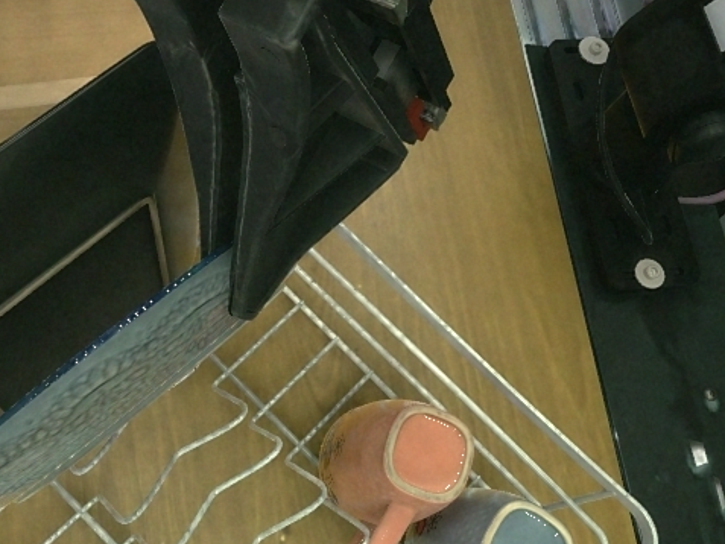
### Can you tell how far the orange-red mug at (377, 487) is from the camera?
36.7 cm

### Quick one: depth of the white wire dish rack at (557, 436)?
38.1 cm

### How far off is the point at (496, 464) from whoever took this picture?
43.5 cm

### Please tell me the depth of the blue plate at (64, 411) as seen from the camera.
22.9 cm

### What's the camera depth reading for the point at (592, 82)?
58.5 cm

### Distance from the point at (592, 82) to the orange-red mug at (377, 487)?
36.6 cm

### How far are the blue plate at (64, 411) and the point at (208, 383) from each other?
24.2 cm

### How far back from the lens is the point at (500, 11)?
61.5 cm

